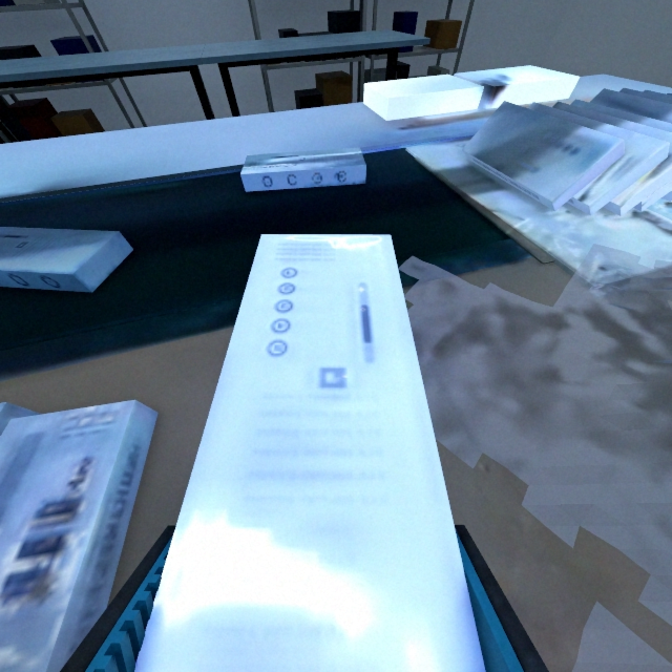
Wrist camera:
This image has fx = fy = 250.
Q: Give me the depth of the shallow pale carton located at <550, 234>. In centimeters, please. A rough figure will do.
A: 34
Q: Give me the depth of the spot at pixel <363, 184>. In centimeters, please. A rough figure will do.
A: 46
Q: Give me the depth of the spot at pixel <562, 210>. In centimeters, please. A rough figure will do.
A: 37
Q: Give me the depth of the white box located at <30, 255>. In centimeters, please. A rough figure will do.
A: 31
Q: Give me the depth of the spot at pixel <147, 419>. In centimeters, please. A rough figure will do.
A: 20
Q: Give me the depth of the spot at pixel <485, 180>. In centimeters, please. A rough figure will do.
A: 44
